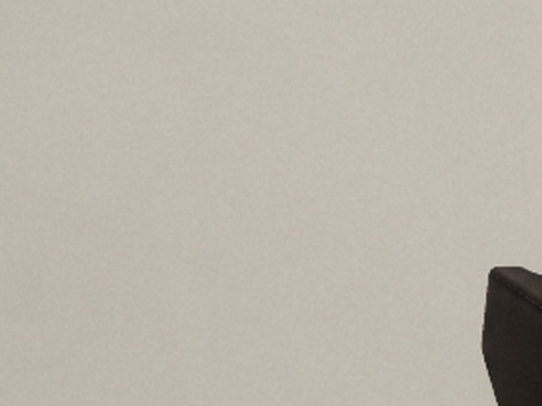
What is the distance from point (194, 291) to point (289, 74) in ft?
0.151

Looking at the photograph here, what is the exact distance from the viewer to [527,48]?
0.301 metres

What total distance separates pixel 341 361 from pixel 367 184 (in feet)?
0.115

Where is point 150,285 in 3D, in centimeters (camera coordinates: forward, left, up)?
(29.6, 2.3, -1.6)

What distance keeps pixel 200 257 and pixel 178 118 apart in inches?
1.07

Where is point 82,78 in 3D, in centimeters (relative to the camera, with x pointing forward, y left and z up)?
(29.3, 3.6, 2.4)

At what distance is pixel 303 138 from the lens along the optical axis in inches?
11.72

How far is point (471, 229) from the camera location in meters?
0.302

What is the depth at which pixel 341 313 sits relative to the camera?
30.0 centimetres

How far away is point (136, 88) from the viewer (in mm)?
294

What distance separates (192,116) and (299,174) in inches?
0.93

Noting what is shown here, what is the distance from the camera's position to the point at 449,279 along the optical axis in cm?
30.2

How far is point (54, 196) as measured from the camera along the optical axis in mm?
294

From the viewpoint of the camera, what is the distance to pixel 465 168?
30.1cm

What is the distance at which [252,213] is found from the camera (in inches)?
11.71

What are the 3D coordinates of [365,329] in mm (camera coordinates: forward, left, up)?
(301, -19, -25)
